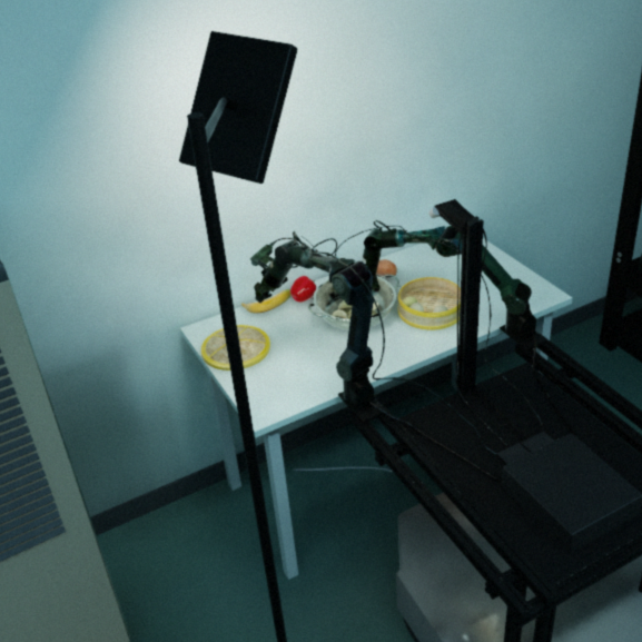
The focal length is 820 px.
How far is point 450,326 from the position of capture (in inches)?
105.36

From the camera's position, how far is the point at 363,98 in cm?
268.1

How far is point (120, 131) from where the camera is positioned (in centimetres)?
234.9

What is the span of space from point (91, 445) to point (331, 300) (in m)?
0.956

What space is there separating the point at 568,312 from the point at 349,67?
178.4cm

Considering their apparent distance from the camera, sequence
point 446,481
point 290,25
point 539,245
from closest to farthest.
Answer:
point 446,481 < point 290,25 < point 539,245

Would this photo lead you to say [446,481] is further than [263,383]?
No

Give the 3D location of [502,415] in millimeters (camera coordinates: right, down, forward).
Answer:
(520, 271, 2331)

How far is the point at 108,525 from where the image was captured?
3.054 meters

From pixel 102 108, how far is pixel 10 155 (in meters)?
0.276

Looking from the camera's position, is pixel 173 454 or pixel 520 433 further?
pixel 173 454

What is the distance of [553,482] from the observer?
2029 mm

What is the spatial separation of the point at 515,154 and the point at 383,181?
1.990 ft

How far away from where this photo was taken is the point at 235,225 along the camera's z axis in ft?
8.816

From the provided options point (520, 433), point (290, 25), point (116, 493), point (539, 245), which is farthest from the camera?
point (539, 245)

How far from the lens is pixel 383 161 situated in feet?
9.347

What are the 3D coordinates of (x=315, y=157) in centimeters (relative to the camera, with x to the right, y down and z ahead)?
(-1.8, -54.0, 270.5)

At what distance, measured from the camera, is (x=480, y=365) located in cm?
366.2

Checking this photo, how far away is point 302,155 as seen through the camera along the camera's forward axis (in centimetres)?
267.6

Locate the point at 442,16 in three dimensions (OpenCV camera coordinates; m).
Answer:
(0.399, -1.003, 2.669)

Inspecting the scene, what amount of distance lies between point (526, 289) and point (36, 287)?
4.873ft

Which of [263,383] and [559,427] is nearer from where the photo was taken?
[559,427]

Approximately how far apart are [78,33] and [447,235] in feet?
3.874
